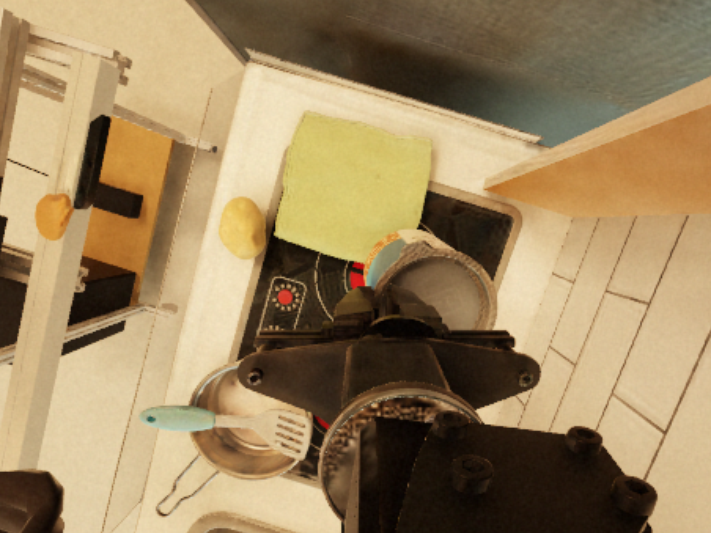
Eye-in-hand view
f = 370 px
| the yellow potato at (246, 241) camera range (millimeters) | 280 |
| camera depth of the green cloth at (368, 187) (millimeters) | 287 |
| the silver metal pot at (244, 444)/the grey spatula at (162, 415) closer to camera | grey spatula |
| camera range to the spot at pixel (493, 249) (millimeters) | 293 |
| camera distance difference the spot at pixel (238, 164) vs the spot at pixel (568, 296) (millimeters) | 44 |
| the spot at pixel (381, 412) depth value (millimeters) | 81 |
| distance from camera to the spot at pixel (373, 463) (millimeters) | 66 |
